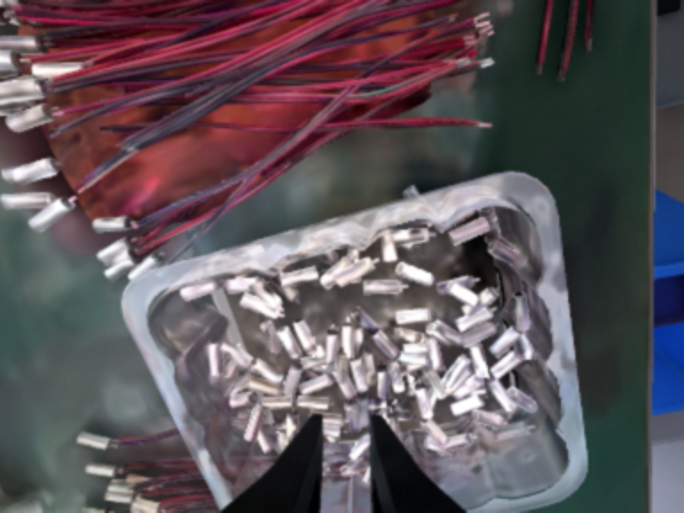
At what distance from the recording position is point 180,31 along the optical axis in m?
0.124

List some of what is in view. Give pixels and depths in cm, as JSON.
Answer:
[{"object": "red black wire", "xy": [545, 13], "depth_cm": 12.9}]

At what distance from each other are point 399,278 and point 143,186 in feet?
0.340

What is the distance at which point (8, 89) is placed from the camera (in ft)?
0.374

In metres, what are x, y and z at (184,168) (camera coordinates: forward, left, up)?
(0.150, 0.058, 0.032)

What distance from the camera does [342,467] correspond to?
17.6 cm

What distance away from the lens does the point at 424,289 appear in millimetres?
160

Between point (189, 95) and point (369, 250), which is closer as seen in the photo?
point (189, 95)

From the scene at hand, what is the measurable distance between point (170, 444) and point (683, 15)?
33.03 inches

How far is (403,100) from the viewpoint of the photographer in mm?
141

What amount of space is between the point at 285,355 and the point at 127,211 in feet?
0.279

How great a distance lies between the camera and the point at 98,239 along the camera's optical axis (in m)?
0.164

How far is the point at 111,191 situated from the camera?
154 mm

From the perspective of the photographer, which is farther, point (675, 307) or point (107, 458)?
point (675, 307)

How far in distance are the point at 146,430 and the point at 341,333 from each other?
107mm

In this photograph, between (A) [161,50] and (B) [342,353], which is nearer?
(A) [161,50]

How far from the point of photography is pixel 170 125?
0.127 metres

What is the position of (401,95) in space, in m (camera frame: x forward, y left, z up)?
(0.132, -0.020, 0.053)
